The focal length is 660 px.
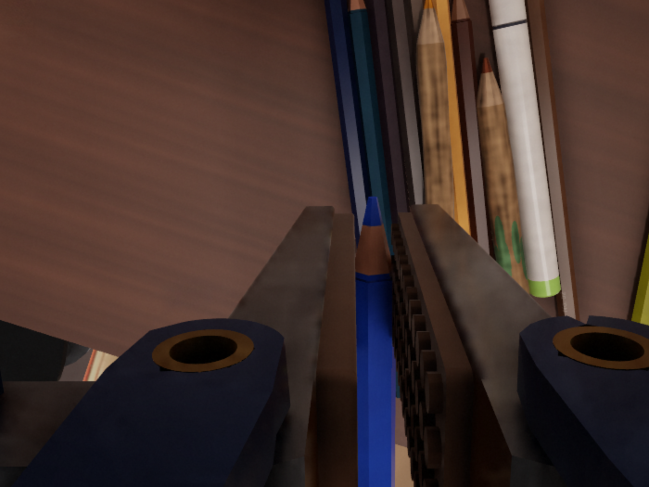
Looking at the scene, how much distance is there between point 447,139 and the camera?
22.3 cm

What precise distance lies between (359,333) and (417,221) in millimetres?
21

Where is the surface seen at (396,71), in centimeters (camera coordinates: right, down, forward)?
(2.5, -5.9, 22.7)

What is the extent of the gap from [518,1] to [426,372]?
19.4 centimetres

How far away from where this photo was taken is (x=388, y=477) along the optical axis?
4.15 inches

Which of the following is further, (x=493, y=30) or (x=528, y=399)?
(x=493, y=30)

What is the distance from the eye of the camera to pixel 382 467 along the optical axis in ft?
0.34

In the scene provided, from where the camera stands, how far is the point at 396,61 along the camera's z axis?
8.88 inches

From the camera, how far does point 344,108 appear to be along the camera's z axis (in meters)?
0.23

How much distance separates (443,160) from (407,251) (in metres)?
0.15

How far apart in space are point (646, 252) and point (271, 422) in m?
0.24

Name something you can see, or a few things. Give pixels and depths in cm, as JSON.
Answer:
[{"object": "white marker", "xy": [515, 108], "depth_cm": 22.3}, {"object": "teal coloured pencil", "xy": [369, 110], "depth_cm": 22.9}, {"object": "navy coloured pencil", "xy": [357, 196], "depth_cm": 23.8}, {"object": "bark pencil", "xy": [431, 93], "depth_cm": 21.8}, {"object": "dark purple coloured pencil", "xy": [382, 29], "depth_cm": 22.2}]

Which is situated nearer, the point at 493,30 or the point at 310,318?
the point at 310,318

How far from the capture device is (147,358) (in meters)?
0.04

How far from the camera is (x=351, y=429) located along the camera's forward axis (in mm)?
49

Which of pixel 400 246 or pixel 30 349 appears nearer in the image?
pixel 400 246

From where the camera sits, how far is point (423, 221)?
88mm

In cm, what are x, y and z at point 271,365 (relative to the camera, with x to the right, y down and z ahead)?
(-0.3, 0.7, 3.7)
